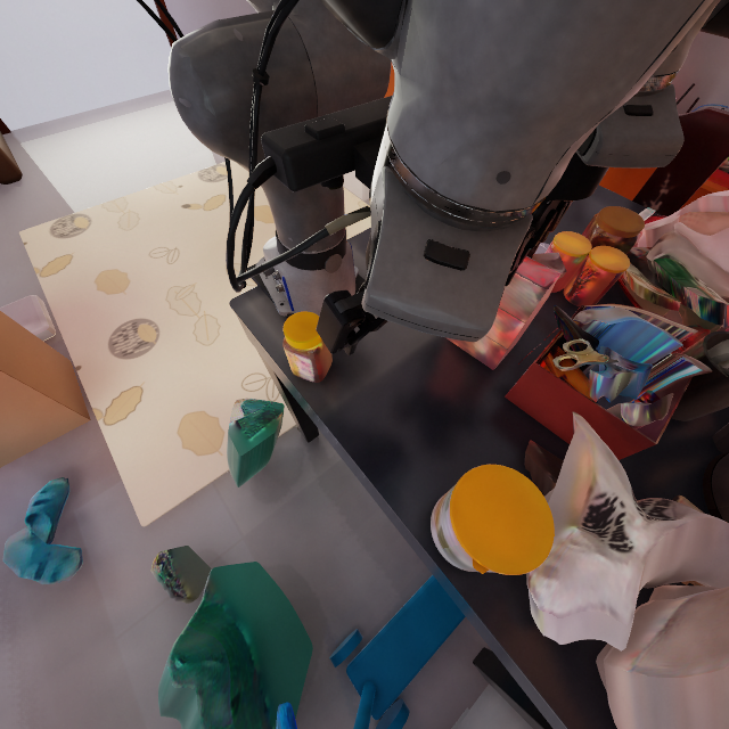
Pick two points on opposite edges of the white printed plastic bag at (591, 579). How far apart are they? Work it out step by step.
Actual size ≈ 19.6 cm
Edges: (550, 637), (651, 497)
Size in pixels = √((651 - 550)² + (637 - 497)²) = 173 px
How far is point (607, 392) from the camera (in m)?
0.42
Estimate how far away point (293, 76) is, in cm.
32.8
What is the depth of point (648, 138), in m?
0.24
